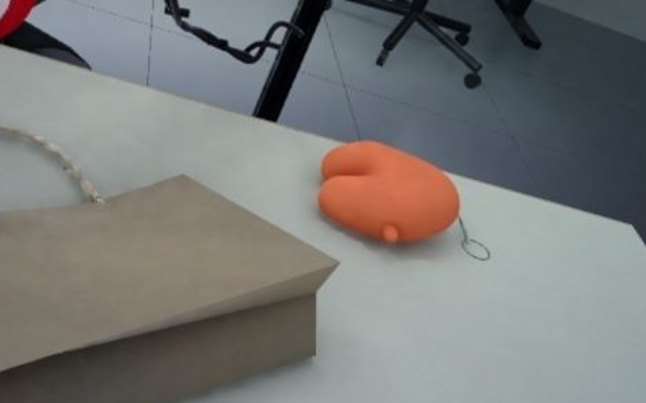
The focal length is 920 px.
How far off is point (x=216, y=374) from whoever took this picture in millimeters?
487
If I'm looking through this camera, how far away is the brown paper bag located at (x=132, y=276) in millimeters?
461
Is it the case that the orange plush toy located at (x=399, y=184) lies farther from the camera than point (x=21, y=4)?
yes
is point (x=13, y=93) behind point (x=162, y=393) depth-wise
yes
